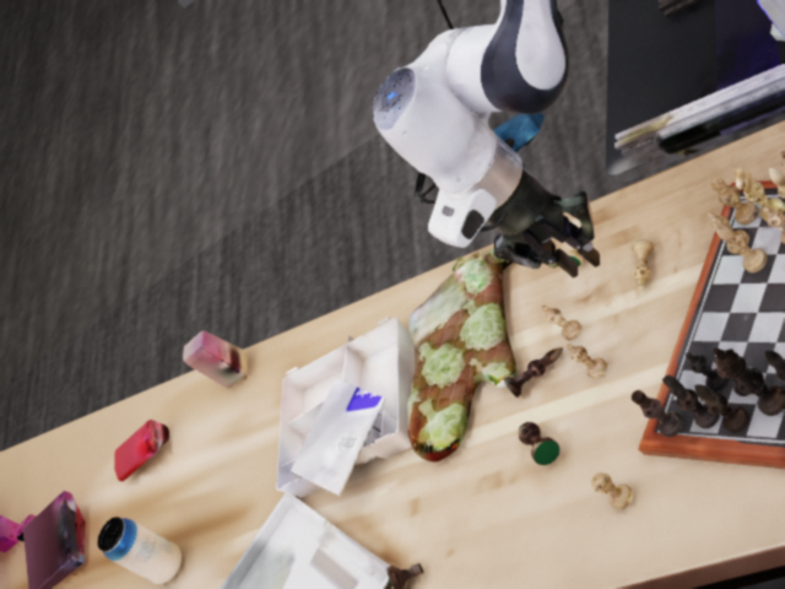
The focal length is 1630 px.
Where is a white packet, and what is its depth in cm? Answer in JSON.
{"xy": [340, 410], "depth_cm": 231.3}
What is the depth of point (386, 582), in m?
2.120
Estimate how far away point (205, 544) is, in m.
2.448
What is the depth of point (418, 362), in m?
2.280
